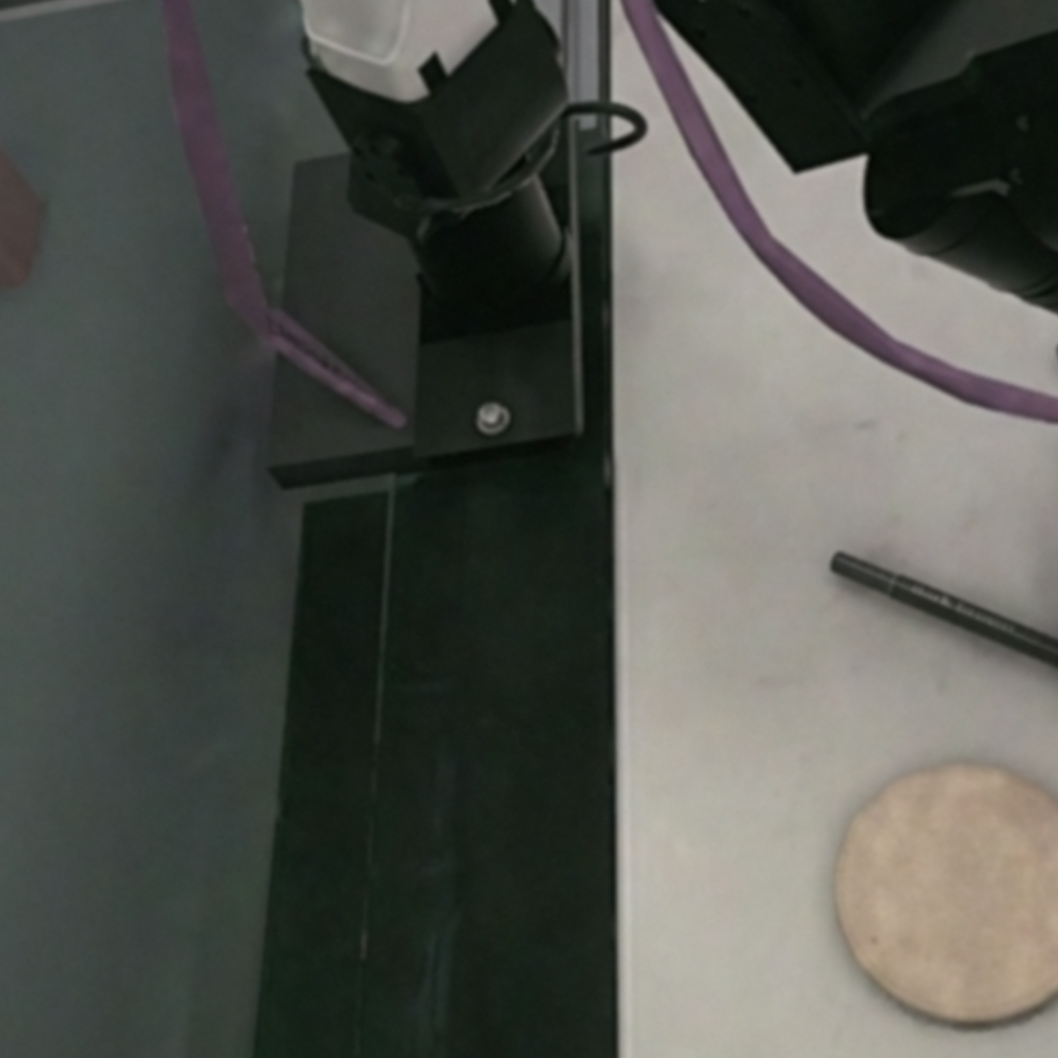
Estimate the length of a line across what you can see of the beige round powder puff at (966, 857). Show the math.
True span ≈ 9.3 cm
Edges: (966, 764), (966, 1021)
Apparent span = 1021 - 764 = 257 px
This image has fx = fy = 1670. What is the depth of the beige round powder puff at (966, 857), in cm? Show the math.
Depth = focal length × true span / apparent span = 1670 × 9.3 / 257 = 60.4 cm
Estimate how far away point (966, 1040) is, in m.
0.57
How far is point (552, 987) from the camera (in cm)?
60.2
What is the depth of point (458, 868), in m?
0.63
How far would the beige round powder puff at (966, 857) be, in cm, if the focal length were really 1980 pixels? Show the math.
Depth = focal length × true span / apparent span = 1980 × 9.3 / 257 = 71.6 cm
